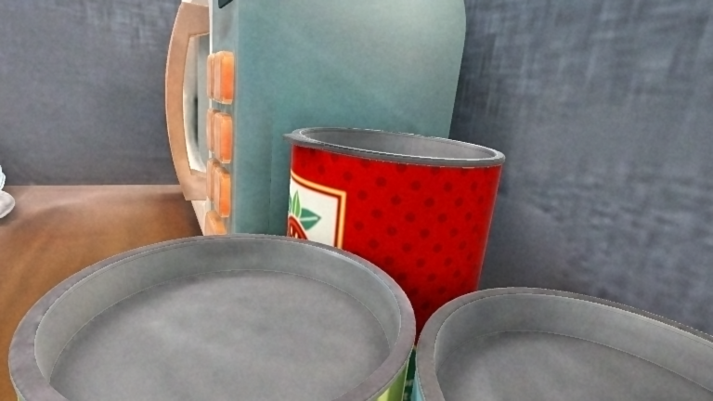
what is distance of pixel (80, 187) to the camera
=> I'd say 297 mm.
does pixel (521, 354) sit further than 140 mm away from the lens
Write 1 for yes and 0 for no.
=> 0
Nearer to camera: pixel (76, 324), or pixel (467, 231)?
=> The closer one is pixel (76, 324).
